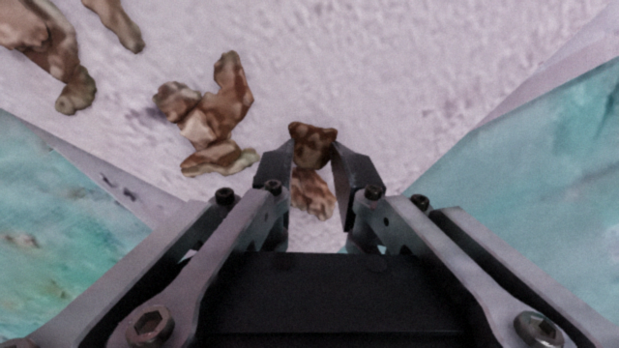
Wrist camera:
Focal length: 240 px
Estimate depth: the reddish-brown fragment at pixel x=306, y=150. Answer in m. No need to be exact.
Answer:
Approximately 0.14 m.
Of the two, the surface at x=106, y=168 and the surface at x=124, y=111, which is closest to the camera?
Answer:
That would be the surface at x=124, y=111.
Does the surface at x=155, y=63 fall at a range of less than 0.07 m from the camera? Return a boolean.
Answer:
false
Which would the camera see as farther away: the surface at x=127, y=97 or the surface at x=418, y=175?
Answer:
It's the surface at x=418, y=175.
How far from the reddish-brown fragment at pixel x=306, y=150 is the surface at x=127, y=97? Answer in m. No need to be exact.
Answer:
It comes to 0.11 m.
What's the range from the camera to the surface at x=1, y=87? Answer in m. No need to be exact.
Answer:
Around 0.14 m.
